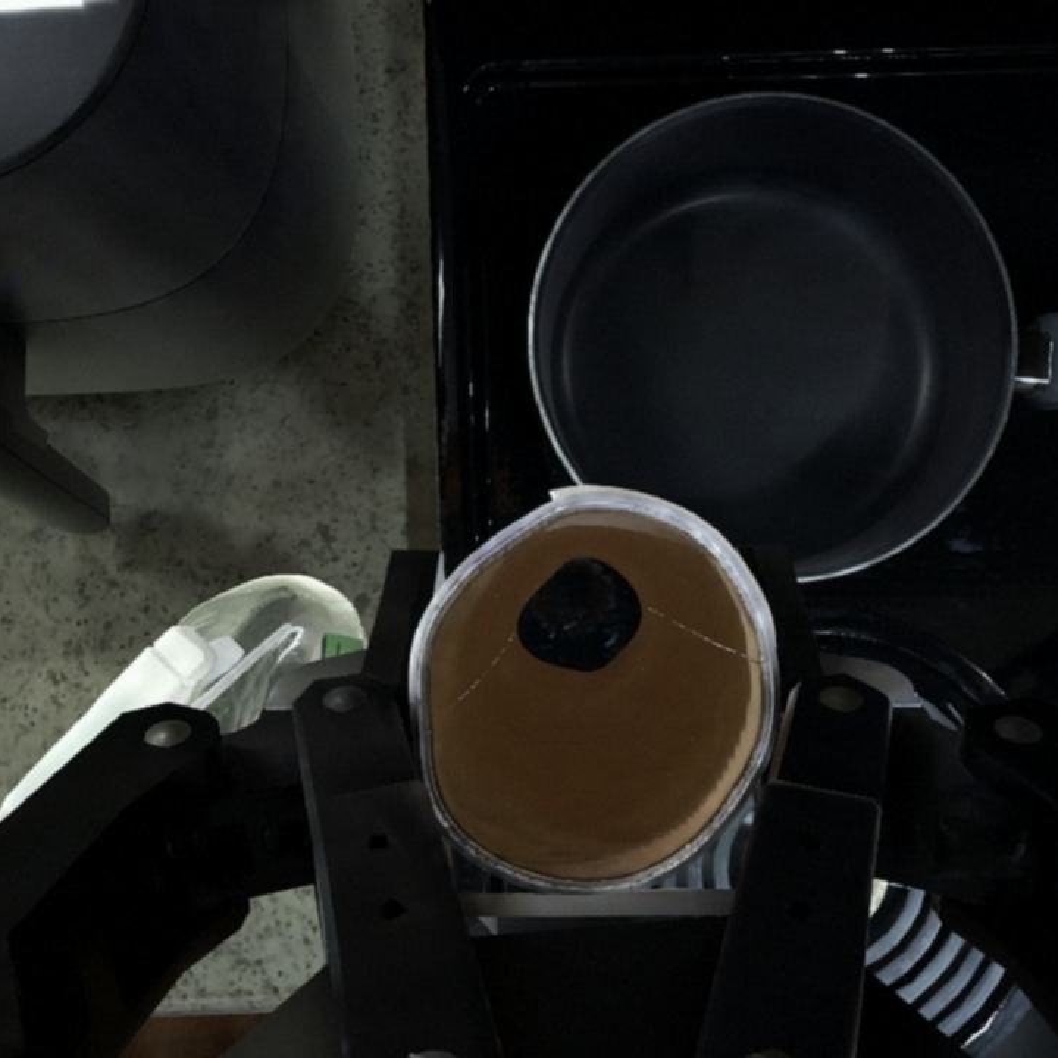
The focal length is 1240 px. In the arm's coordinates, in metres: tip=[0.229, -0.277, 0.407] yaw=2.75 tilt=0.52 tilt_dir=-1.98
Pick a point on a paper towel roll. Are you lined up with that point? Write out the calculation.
Paper towel roll: pixel (515, 726)
Where the gripper would land: (580, 590)
Offset right in the picture ≈ -0.015 m
Offset up in the picture ≈ -0.027 m
Picture right, in the arm's axes = (cos(yaw), sin(yaw)) = (cos(2.75), sin(2.75)) = (-0.924, 0.382)
Picture up, in the arm's axes = (-sin(yaw), cos(yaw)) = (-0.382, -0.924)
Move = offset right × picture right + offset up × picture up = -0.015 × (-0.924, 0.382) + (-0.027) × (-0.382, -0.924) = (0.024, 0.019) m
Target = tip + move = (0.229, -0.277) + (0.024, 0.019) = (0.253, -0.258) m
Length of the move = √(0.024² + 0.019²) = 0.031 m
Lined up (within 0.02 m)? 0.031 ≥ 0.02, so no
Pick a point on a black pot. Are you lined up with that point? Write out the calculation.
Black pot: pixel (816, 279)
Where the gripper would land: (580, 590)
Offset right in the picture ≈ 0.109 m
Offset up in the picture ≈ 0.143 m
Picture right, in the arm's axes = (cos(yaw), sin(yaw)) = (cos(2.75), sin(2.75)) = (-0.924, 0.382)
Picture up, in the arm's axes = (-sin(yaw), cos(yaw)) = (-0.382, -0.924)
Move = offset right × picture right + offset up × picture up = 0.109 × (-0.924, 0.382) + 0.143 × (-0.382, -0.924) = (-0.155, -0.090) m
Target = tip + move = (0.229, -0.277) + (-0.155, -0.090) = (0.074, -0.367) m
Length of the move = √((-0.155)² + (-0.090)²) = 0.179 m
Lined up (within 0.02 m)? 0.179 ≥ 0.02, so no
